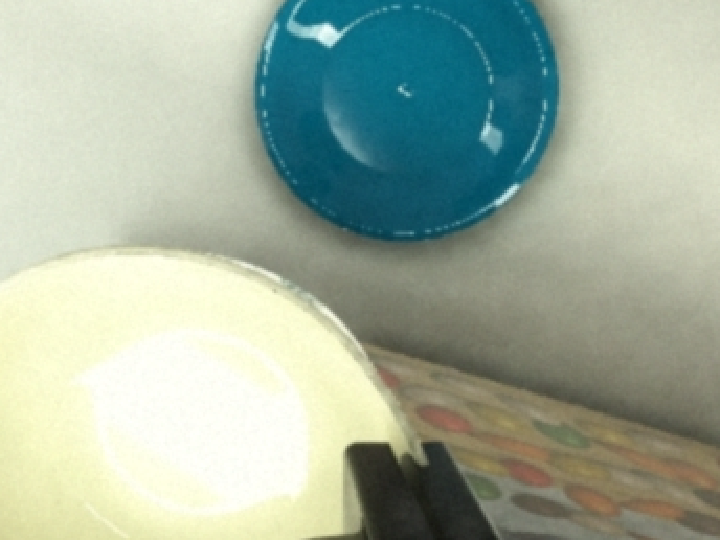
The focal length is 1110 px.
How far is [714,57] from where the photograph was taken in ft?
1.232

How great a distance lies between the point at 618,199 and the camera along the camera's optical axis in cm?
39.0

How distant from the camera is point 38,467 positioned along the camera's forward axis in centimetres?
19.4

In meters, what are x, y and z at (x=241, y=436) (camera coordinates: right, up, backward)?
(-0.021, -0.030, -0.197)

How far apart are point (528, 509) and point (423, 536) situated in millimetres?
176

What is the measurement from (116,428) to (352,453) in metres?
0.055

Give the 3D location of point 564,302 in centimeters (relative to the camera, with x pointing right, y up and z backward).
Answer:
(7.1, -1.2, -40.1)

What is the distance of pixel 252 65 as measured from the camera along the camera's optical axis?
0.388m

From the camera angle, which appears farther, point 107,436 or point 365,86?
point 365,86

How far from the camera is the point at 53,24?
0.390 meters

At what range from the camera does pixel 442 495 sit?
0.494 feet

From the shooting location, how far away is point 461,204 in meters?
0.385

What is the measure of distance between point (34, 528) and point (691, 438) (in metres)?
0.281

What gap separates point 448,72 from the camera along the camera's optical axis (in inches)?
14.83

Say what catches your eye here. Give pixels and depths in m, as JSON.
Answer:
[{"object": "teal plate", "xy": [405, 99], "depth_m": 0.382}]

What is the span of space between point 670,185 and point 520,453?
0.357 ft
